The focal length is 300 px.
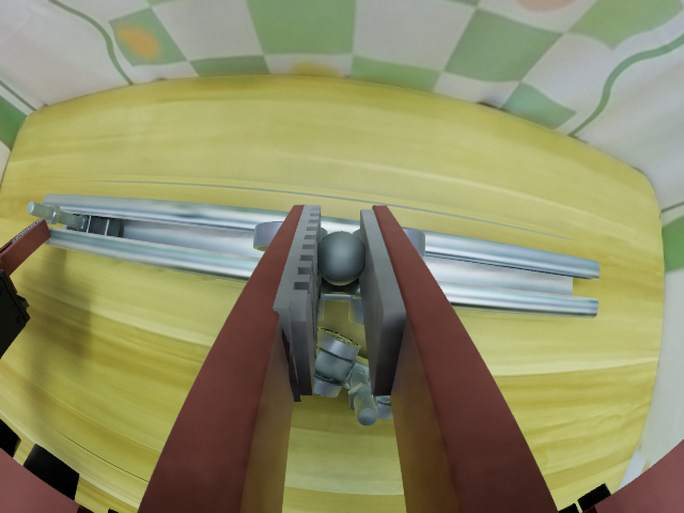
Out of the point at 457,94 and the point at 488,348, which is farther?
the point at 457,94

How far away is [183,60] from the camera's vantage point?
231 millimetres

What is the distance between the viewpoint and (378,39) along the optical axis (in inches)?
8.03

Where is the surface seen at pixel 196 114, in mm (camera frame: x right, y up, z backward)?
(-143, 139, -244)

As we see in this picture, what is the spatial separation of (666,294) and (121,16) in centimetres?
71.5

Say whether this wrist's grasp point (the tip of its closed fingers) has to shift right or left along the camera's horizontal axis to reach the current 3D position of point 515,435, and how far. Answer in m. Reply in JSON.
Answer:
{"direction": "right", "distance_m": 0.015}

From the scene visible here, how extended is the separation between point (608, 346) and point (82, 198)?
1.830ft

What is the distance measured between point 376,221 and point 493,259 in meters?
0.166

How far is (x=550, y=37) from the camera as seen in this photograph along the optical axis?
15.3cm

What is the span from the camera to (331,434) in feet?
0.707

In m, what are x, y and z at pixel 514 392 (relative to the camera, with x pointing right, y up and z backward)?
(0.159, -0.126, -0.222)

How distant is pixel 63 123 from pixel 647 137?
74.0 centimetres

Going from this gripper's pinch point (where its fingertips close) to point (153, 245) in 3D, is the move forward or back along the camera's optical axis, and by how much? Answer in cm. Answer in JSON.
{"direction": "forward", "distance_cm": 11.4}

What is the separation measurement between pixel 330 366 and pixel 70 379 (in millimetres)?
300

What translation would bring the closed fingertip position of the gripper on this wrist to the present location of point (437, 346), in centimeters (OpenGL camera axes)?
(1.1, -1.4, 4.6)

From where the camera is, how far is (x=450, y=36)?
0.181 m

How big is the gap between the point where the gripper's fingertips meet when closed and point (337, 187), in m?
0.170

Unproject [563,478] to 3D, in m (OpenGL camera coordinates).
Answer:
(0.262, -0.262, -0.209)

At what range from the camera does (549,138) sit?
0.251 meters

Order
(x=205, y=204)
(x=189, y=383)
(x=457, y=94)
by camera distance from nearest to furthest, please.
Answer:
(x=205, y=204) < (x=189, y=383) < (x=457, y=94)

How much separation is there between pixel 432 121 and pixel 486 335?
19.8 cm

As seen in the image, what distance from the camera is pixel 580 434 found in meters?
0.216

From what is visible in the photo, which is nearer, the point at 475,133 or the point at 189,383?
the point at 189,383

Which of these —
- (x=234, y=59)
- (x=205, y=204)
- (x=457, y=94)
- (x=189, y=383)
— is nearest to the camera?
(x=205, y=204)

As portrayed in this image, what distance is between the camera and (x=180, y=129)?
242mm

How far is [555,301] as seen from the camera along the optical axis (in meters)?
0.192

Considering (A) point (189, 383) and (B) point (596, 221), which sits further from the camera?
(B) point (596, 221)
